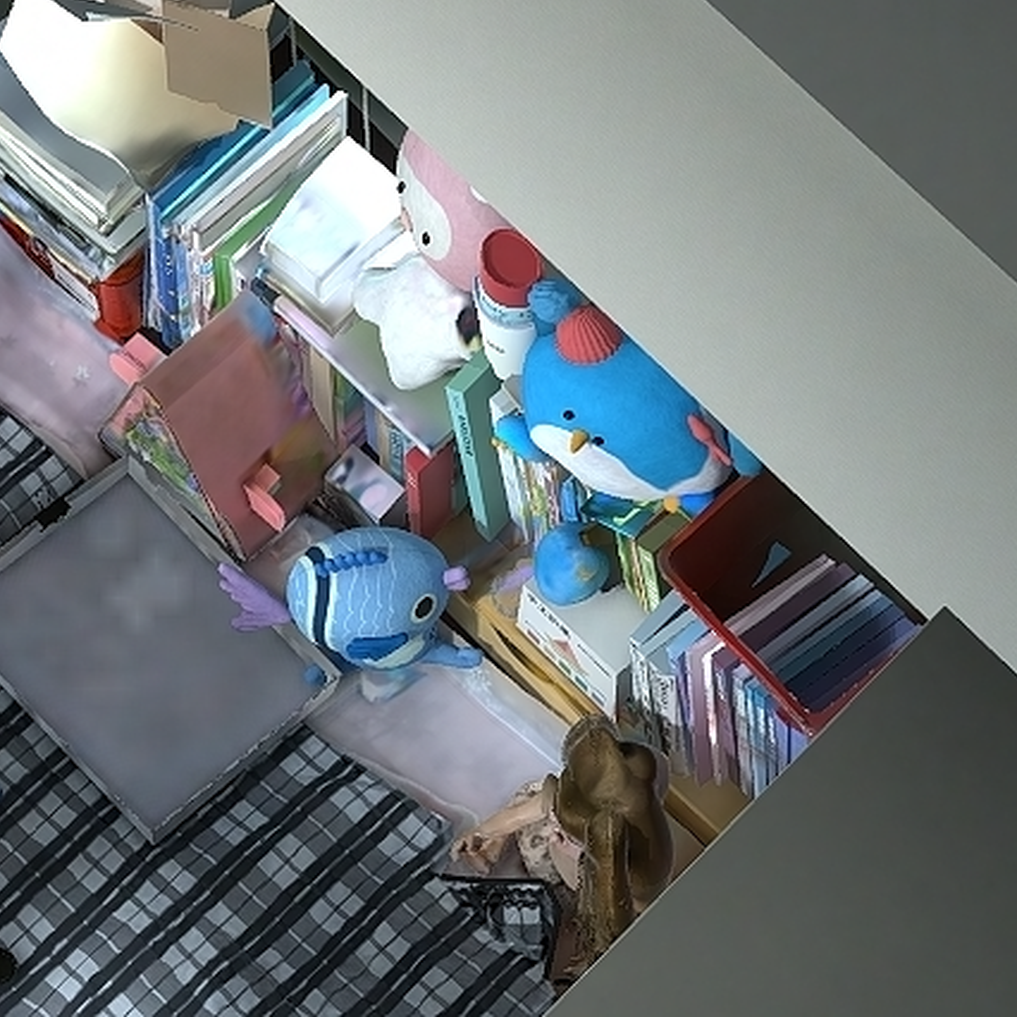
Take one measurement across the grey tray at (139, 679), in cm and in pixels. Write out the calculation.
Real size ~ 22.5 cm
Edges: (45, 731), (228, 557)
Size in pixels = sqrt((228 - 45)**2 + (731 - 557)**2) = 253 px
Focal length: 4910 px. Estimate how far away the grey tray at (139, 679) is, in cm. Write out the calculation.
Distance from the camera = focal length * real size / size in pixels = 4910 * 22.5 / 253 = 436.7 cm
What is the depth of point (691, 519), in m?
4.118
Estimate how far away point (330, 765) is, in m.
4.351
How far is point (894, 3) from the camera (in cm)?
294.7
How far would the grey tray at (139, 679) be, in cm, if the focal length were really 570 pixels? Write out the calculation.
Distance from the camera = focal length * real size / size in pixels = 570 * 22.5 / 253 = 50.7 cm
